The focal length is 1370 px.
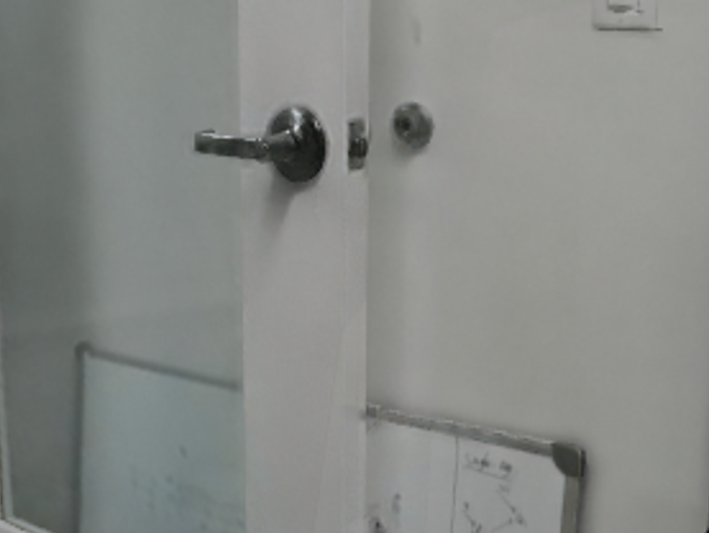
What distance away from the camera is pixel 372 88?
181.3cm

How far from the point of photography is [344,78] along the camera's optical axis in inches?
60.93

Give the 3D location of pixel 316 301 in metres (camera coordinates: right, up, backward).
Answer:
(-0.046, -0.041, -1.630)

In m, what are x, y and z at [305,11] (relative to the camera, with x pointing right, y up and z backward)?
(-0.055, 0.285, -1.569)

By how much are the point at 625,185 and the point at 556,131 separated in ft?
0.354

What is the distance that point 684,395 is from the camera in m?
1.640

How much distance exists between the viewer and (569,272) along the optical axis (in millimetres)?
1698

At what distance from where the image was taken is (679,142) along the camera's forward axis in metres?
1.592

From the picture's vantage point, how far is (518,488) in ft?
5.805

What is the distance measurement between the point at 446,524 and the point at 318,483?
24.2cm

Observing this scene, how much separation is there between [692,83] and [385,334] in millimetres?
537

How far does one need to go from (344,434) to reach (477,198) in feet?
1.148

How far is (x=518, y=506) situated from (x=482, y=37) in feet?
1.951

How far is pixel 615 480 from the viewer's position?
171.0 cm

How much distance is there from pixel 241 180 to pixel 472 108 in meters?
0.302

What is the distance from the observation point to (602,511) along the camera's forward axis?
172.7 centimetres

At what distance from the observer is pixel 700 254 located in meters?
1.601

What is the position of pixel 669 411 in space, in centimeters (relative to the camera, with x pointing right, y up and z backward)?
(37.7, -17.4, -165.4)
